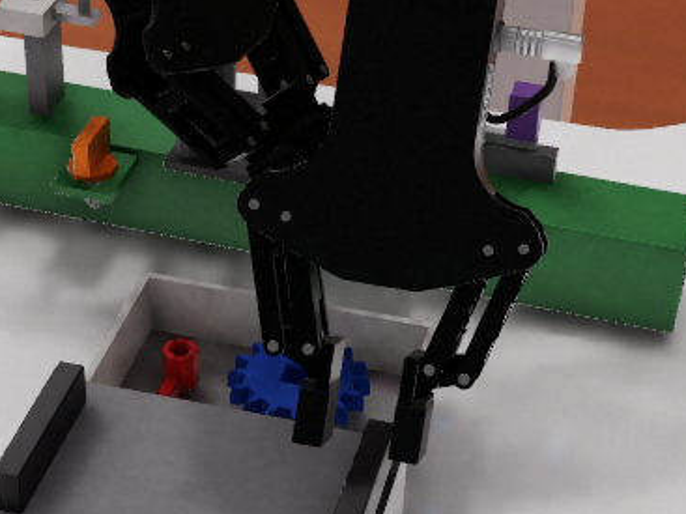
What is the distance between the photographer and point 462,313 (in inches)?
21.07

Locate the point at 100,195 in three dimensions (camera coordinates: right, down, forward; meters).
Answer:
(-0.091, -0.023, 0.698)

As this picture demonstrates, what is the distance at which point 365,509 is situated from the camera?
54.3 cm

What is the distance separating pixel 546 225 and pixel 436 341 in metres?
0.16

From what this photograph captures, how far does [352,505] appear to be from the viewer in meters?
0.54

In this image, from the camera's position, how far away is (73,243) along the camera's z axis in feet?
2.41

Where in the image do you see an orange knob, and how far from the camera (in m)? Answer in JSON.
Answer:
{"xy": [96, 165], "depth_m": 0.703}

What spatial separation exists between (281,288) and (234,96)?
9.3 centimetres

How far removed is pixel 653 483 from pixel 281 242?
17.5 centimetres

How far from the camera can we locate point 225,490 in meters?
0.57

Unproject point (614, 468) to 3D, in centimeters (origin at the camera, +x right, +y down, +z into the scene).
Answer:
(9.4, 7.3, 63.7)

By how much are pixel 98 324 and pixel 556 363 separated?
0.17 m

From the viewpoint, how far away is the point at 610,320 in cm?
70.2

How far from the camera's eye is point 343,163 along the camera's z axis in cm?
53.5

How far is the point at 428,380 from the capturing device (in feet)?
1.77
